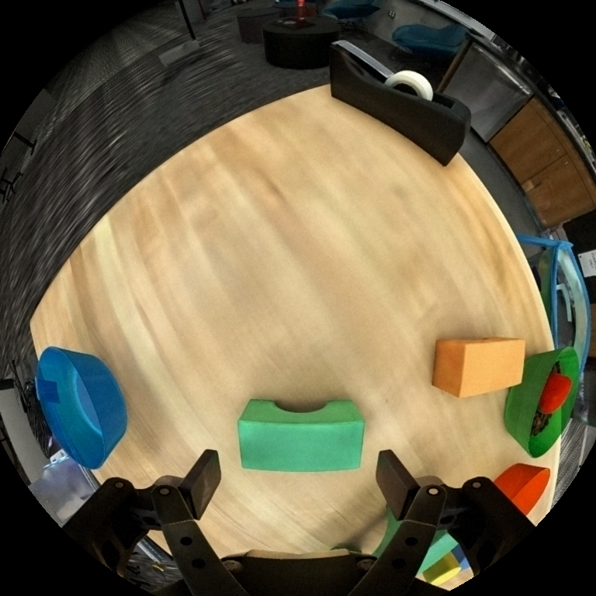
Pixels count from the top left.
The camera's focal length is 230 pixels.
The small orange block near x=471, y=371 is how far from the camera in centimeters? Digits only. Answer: 12
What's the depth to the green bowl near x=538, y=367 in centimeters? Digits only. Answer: 12
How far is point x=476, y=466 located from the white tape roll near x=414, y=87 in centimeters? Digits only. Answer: 38
